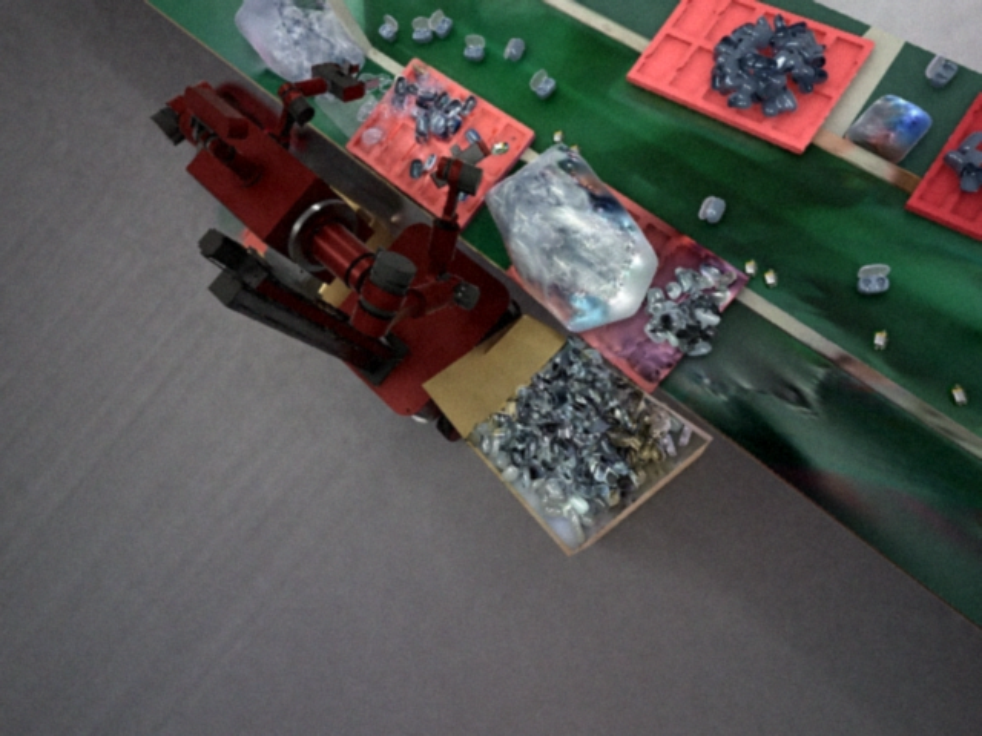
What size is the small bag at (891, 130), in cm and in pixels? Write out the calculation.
True size ≈ 14.3 cm
Edge pixels: (867, 109), (911, 147)
Size in the image = √((911 - 867)² + (147 - 109)²) = 58 px
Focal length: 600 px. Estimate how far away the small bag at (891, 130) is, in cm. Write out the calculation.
Depth = focal length · true size / size in the image = 600 · 14.3 / 58 = 147.9 cm
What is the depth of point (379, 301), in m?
1.232
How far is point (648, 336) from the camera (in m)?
1.566
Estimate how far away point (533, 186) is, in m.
1.602
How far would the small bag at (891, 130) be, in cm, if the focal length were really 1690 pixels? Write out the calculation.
Depth = focal length · true size / size in the image = 1690 · 14.3 / 58 = 416.7 cm
